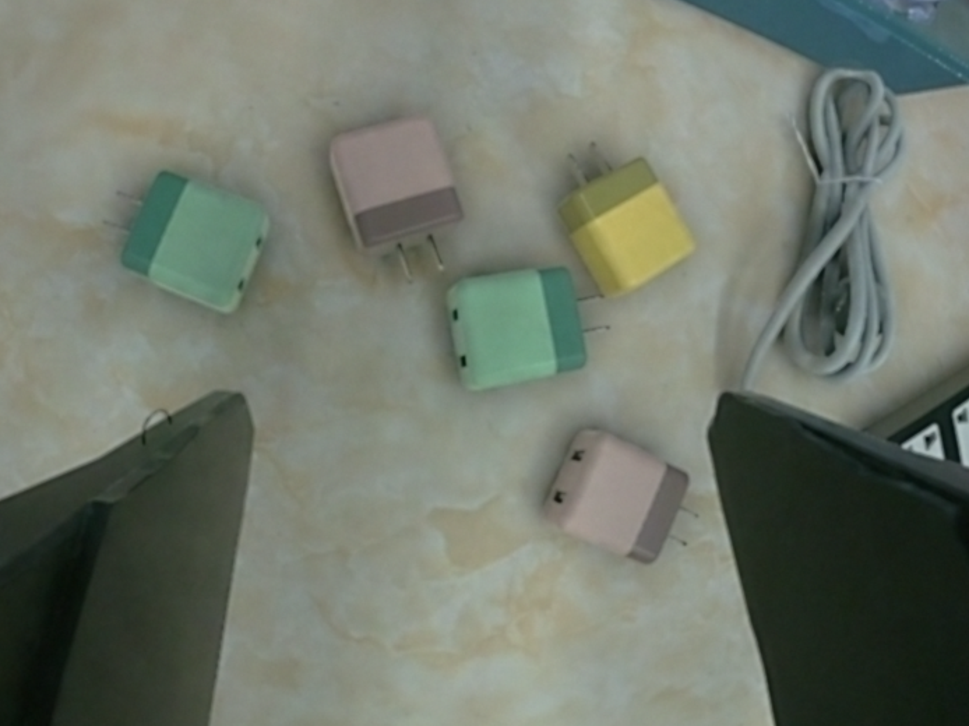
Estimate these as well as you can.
Taken left-right from the claw, the bundled grey cable near 844,309 is located 194 mm right.
Between the pink plug near 404,208 and the yellow plug near 622,210, the end-of-arm tool is nearest to the pink plug.
The remaining forward travel before the fingers are even with the bundled grey cable near 844,309 is 135 mm.
The straight-line distance between the gripper tips and the green plug near 525,319 is 158 mm.
Depth-wise, along the approach, pixel 669,52 lies in front of the fingers by 247 mm.
The side of the gripper that pixel 669,52 is on is the right.
From the hand's current position, pixel 219,383 is to the left.
